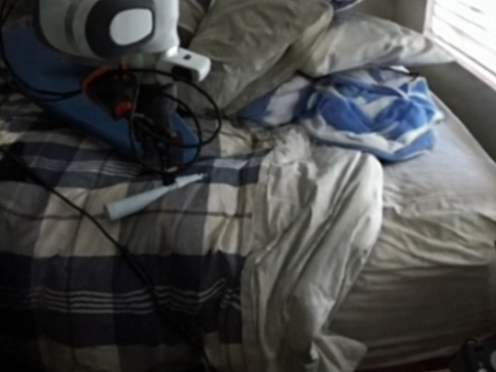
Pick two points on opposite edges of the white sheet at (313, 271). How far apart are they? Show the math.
Physical size ≈ 18.6 cm
Endpoints: (244, 264), (357, 277)
Apparent size = √((357 - 244)² + (277 - 264)²) = 114 px
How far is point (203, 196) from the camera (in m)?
0.82
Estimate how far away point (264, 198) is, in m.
0.81
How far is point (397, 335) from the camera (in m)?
0.85
